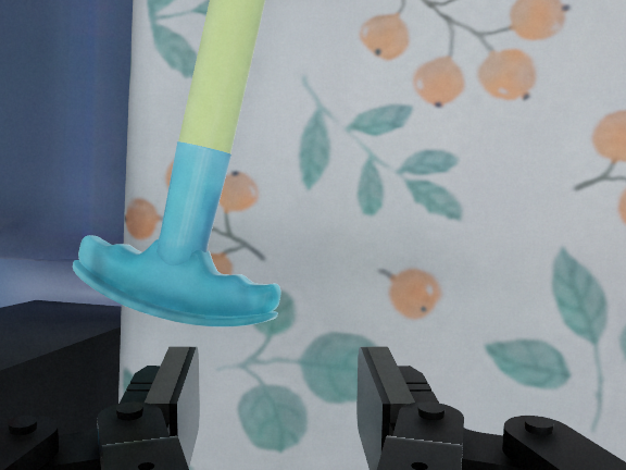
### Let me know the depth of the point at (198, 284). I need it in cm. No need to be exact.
25 cm

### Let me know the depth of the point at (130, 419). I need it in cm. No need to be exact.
14 cm

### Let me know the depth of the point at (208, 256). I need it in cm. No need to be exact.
26 cm

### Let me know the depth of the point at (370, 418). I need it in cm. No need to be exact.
17 cm

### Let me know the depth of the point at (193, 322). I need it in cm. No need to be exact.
25 cm

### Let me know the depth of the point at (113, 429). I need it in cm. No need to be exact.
14 cm

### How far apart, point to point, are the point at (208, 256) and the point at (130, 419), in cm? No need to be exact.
12 cm

